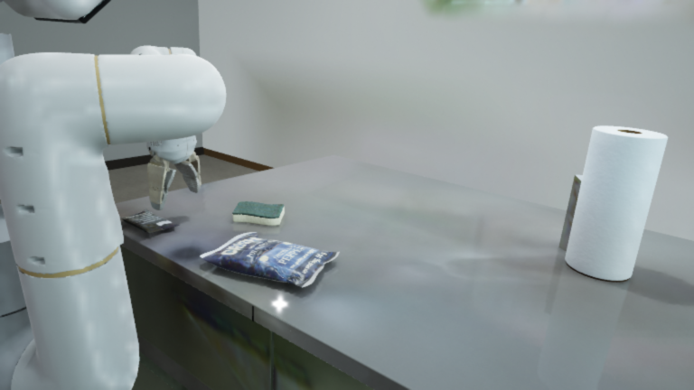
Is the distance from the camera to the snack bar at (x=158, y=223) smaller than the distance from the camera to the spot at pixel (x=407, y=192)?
Yep

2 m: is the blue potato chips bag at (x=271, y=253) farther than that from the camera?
Nope

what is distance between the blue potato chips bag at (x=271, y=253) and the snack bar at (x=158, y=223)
0.306 m

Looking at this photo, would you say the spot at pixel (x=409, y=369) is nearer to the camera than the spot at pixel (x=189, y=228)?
Yep

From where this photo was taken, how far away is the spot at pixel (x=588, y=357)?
0.642 m

